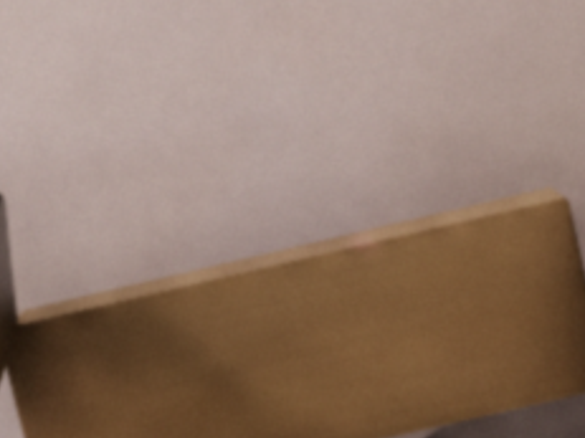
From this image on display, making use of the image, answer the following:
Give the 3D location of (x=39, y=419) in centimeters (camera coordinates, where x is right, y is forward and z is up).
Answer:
(-3.3, 18.8, -2.6)

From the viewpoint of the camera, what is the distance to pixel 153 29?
23.5 cm

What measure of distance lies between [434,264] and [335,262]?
0.041 feet

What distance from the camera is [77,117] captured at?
0.237m

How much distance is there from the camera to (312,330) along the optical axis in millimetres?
185

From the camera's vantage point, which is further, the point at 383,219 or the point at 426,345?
the point at 383,219

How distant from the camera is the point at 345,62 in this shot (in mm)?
232

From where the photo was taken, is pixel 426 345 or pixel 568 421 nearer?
pixel 426 345

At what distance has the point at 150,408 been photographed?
0.187 m

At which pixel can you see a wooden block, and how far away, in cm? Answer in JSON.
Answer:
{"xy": [406, 317], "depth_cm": 18.4}

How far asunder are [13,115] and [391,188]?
0.063 m

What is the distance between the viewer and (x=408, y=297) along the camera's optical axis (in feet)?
0.602

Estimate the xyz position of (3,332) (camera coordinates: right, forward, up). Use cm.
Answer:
(-3.6, 18.2, -1.4)

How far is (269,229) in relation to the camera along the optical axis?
23.6cm

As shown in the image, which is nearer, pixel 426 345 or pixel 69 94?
pixel 426 345

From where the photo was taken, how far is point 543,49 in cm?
22.9
